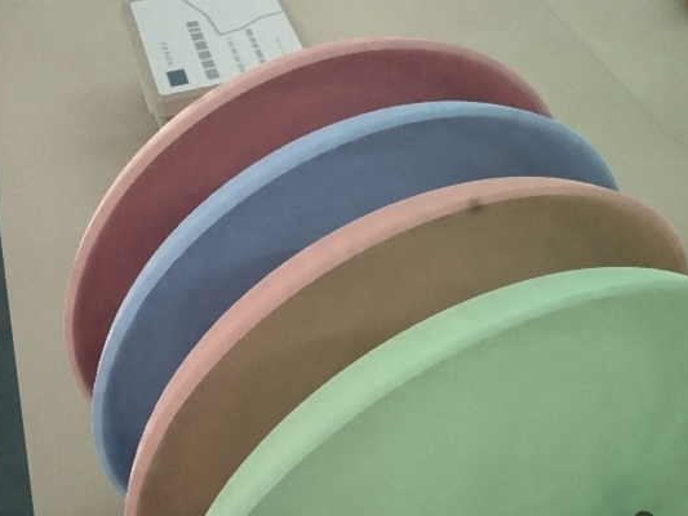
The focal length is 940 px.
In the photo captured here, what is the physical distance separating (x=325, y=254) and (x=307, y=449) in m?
0.05

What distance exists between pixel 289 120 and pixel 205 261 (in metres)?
0.06

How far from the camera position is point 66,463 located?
40.2 cm

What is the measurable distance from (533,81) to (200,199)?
0.34 meters

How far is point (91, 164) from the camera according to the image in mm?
540

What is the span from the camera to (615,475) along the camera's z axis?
31.0cm

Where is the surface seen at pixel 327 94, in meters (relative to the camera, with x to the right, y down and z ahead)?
(-0.005, -0.052, 0.298)

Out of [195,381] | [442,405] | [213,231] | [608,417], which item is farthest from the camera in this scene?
[608,417]

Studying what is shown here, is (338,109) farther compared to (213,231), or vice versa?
(338,109)

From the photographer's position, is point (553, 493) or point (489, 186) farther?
point (553, 493)

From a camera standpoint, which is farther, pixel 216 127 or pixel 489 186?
pixel 216 127

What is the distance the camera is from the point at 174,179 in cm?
29.5

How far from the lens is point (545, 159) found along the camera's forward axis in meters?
0.30

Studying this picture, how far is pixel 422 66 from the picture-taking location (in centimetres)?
30.1

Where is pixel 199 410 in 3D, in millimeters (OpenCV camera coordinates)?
(-39, 42, 257)

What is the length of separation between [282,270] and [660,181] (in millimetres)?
356

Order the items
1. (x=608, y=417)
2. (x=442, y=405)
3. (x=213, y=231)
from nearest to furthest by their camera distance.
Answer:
1. (x=442, y=405)
2. (x=213, y=231)
3. (x=608, y=417)

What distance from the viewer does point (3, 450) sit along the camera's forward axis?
1.32 m

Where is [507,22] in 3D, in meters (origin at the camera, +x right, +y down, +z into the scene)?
(0.111, -0.160, 0.634)

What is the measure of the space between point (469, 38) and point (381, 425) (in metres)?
0.43

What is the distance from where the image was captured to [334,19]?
64.1 centimetres

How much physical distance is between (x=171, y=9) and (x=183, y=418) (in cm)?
35.8

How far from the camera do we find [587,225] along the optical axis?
272 mm
